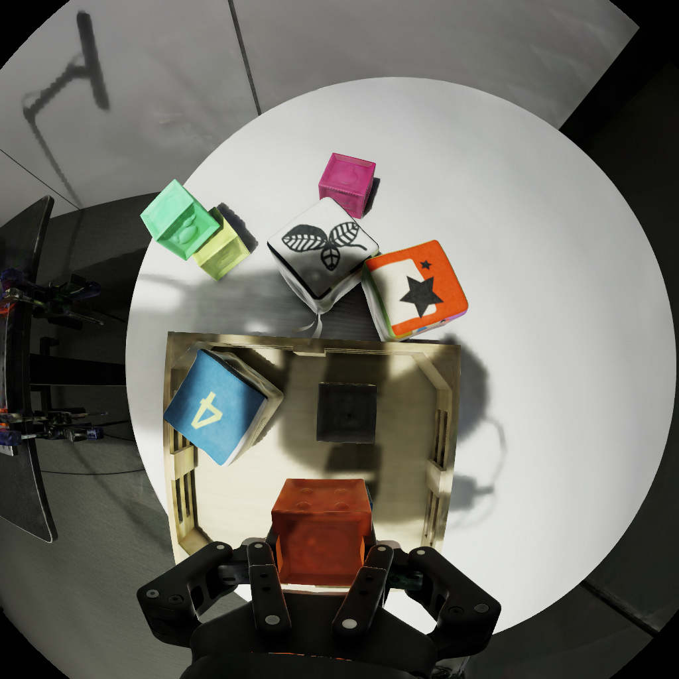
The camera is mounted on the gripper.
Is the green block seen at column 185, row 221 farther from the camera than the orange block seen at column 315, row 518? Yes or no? yes
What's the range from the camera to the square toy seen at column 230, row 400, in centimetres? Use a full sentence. The square toy seen at column 230, row 400 has a depth from the camera of 24.1 centimetres.
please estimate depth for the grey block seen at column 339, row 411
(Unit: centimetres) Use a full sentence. The grey block seen at column 339, row 411 is at a depth of 27.0 centimetres.
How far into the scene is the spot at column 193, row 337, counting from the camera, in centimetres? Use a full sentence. The depth of the spot at column 193, row 337 is 27.7 centimetres.
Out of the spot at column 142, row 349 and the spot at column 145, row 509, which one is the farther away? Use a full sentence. Between the spot at column 142, row 349 and the spot at column 145, row 509, the object deeper in the scene is the spot at column 145, row 509.
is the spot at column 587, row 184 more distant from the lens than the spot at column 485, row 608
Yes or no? yes
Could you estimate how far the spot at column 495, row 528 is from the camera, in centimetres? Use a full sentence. From the lens, the spot at column 495, row 528 is about 30.6 centimetres away.
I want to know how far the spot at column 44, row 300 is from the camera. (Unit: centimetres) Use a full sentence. The spot at column 44, row 300 sits 32.5 centimetres from the camera.
